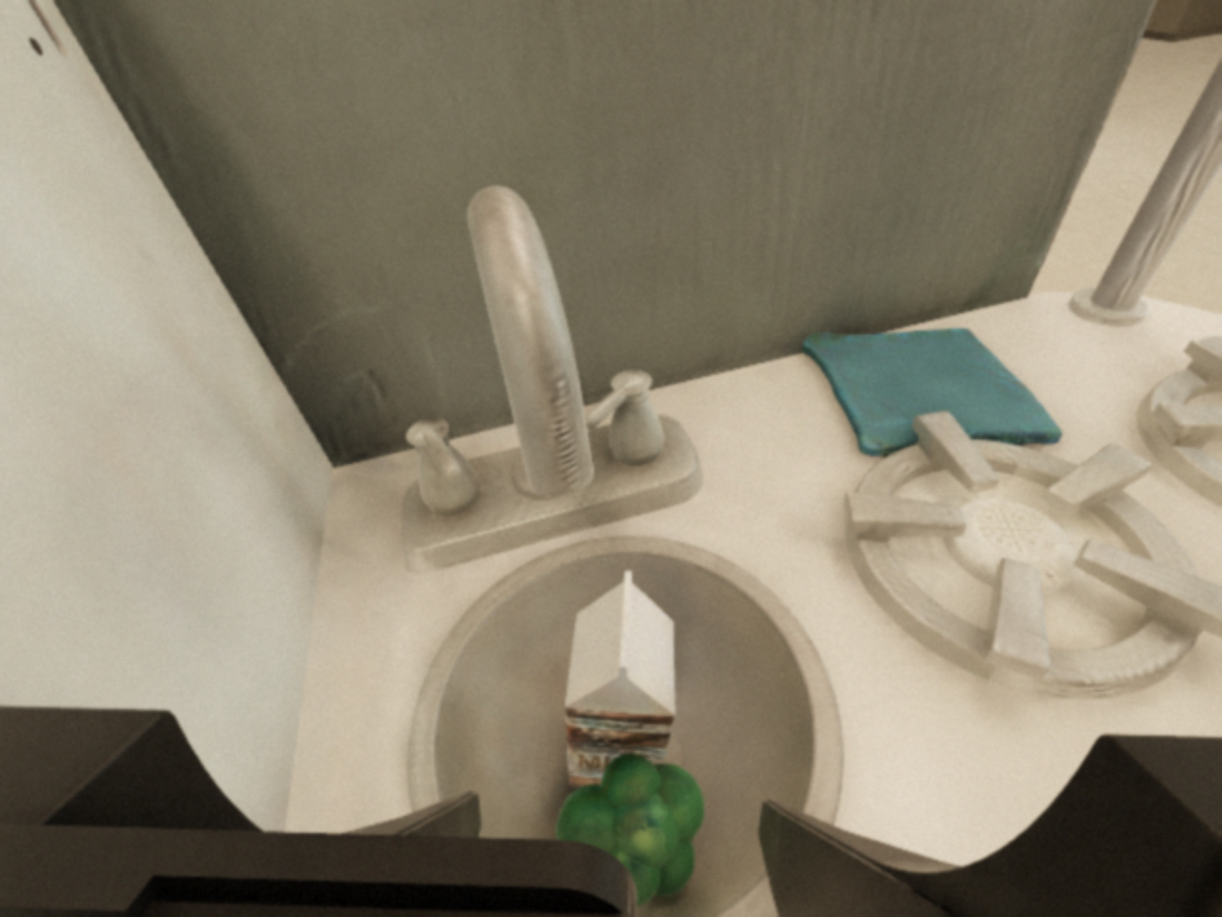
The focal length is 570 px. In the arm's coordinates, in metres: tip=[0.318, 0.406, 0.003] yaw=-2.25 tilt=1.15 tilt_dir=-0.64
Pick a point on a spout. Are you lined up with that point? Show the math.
Spout: at (554, 377)
Where the gripper would land if lowered vertically: (636, 872)
Gap right in the image: about -0.011 m
Gap up in the image: about 0.079 m
Image right, in the arm's axes = (cos(yaw), sin(yaw)) = (cos(-2.25), sin(-2.25)) = (-0.628, -0.778)
Image up, in the arm's axes = (-sin(yaw), cos(yaw)) = (0.778, -0.628)
Move = gap right * image right + gap up * image up = -0.011 * (-0.628, -0.778) + 0.079 * (0.778, -0.628) = (0.068, -0.041) m
Target = tip + move = (0.318, 0.406) + (0.068, -0.041) = (0.386, 0.365) m
Length of the move = sqrt(0.068^2 + (-0.041)^2) = 0.079 m
Lined up (within 0.02 m)? 0.079 >= 0.02, so no
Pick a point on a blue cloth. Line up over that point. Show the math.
Blue cloth: at (884, 373)
Where the gripper would land if lowered vertically: (636, 872)
Gap right in the image: about 0.149 m
Gap up in the image: about 0.240 m
Image right, in the arm's axes = (cos(yaw), sin(yaw)) = (cos(-2.25), sin(-2.25)) = (-0.628, -0.778)
Image up, in the arm's axes = (-sin(yaw), cos(yaw)) = (0.778, -0.628)
Move = gap right * image right + gap up * image up = 0.149 * (-0.628, -0.778) + 0.240 * (0.778, -0.628) = (0.093, -0.267) m
Target = tip + move = (0.318, 0.406) + (0.093, -0.267) = (0.411, 0.139) m
Length of the move = sqrt(0.093^2 + (-0.267)^2) = 0.283 m
Lined up before moving (within 0.02 m)? 0.283 >= 0.02, so no
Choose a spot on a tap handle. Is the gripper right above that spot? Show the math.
Tap handle: at (442, 461)
Where the gripper would land if lowered vertically: (636, 872)
Gap right in the image: about -0.076 m
Gap up in the image: about 0.128 m
Image right, in the arm's axes = (cos(yaw), sin(yaw)) = (cos(-2.25), sin(-2.25)) = (-0.628, -0.778)
Image up, in the arm's axes = (-sin(yaw), cos(yaw)) = (0.778, -0.628)
Move = gap right * image right + gap up * image up = -0.076 * (-0.628, -0.778) + 0.128 * (0.778, -0.628) = (0.147, -0.021) m
Target = tip + move = (0.318, 0.406) + (0.147, -0.021) = (0.465, 0.385) m
Length of the move = sqrt(0.147^2 + (-0.021)^2) = 0.148 m
Lined up (within 0.02 m)? 0.148 >= 0.02, so no
